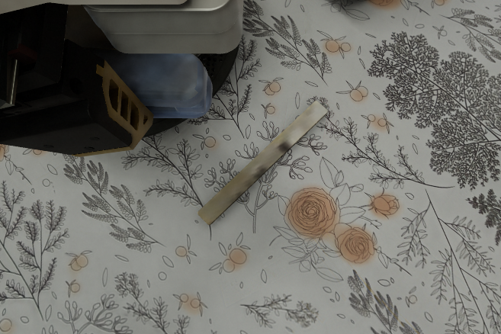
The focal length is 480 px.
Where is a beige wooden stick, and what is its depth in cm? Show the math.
Pixel: (277, 150)
Endpoints: (202, 219), (323, 106)
Size in pixels = √((323 - 202)² + (219 - 106)²) = 166 px
Real size ≈ 13.0 cm
Distance = focal length · real size / size in pixels = 480 · 13.0 / 166 = 37.6 cm
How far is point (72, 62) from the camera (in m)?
0.165
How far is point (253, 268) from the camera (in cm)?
35.2
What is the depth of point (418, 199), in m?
0.364
